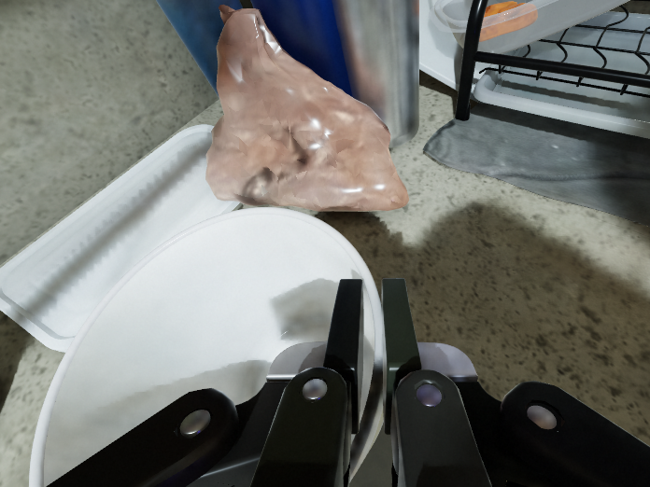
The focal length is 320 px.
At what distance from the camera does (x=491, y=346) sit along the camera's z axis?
22.8 centimetres

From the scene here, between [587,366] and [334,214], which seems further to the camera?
[334,214]

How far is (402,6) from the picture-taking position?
24.3 centimetres

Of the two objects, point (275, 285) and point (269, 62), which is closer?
point (275, 285)

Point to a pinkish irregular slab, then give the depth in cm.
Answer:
[289,109], 30.6 cm

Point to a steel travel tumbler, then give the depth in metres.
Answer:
[389, 6], 0.240 metres

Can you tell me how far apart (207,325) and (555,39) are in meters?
0.508

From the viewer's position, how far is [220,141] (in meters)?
0.349

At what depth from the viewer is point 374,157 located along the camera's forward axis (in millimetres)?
290

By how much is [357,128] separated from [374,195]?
0.069 meters

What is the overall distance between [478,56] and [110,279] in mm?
420

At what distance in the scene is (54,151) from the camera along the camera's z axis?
0.408 metres

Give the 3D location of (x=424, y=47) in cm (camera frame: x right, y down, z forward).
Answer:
(12.7, -24.7, 36.6)

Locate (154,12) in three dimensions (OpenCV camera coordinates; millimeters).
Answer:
(-200, -283, 409)

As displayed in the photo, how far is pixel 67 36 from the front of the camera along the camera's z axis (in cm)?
36.9

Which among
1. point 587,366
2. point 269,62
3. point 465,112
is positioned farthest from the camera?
point 465,112

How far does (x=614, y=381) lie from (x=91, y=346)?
294mm

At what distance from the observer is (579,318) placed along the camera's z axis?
8.61 inches

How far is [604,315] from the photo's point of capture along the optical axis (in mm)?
214
